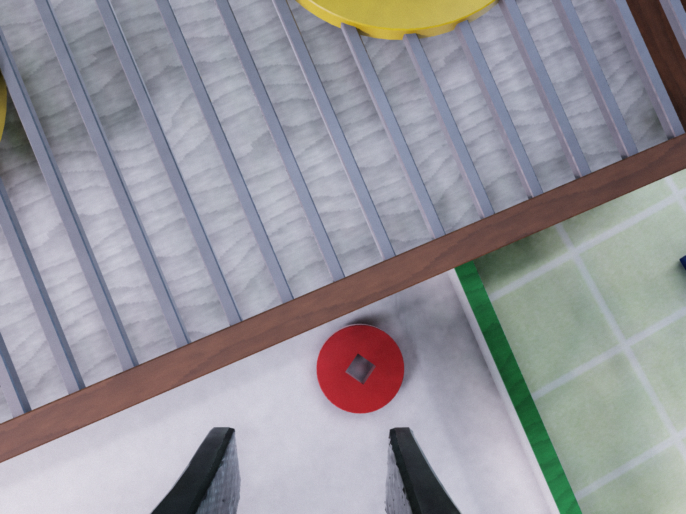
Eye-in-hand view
[request] Distance from the red coin located at 348,387 to the spot at pixel 628,103? Measure in centimetres. Use a full sentence.
[reply] Between the spot at pixel 628,103 and the red coin located at 348,387, the distance is 12.7 centimeters.
[request] How far apart, point to point, are the spot at pixel 184,193 and the spot at pixel 221,316? Measure in centimetres. Use a full sentence.
[reply] A straight line from the spot at pixel 184,193 to the spot at pixel 221,316 would be 4.4 centimeters long.
[request] I'm trying to figure out if the red coin located at 348,387 or the spot at pixel 184,193 is closer to the camera. Which? Use a full sentence.
[reply] Between the red coin located at 348,387 and the spot at pixel 184,193, the one closer to the camera is the spot at pixel 184,193.
[request] Measure the straight-line distance from the spot at pixel 378,172 to the spot at pixel 582,240. Measure in centimetres. Use a full sentence.
[reply] Measured point to point, the spot at pixel 378,172 and the spot at pixel 582,240 are 9.2 centimeters apart.
[request] What is the depth value of the spot at pixel 221,316? Measure in centimetres. Use a full sentence.
[reply] Looking through the camera, the spot at pixel 221,316 is about 15.6 centimeters away.
[request] how far apart the spot at pixel 663,2 and the spot at pixel 126,430
Measure in centimetres. Use a full sentence.
[reply] The direct distance between the spot at pixel 663,2 and the spot at pixel 126,430 works out to 20.3 centimeters.
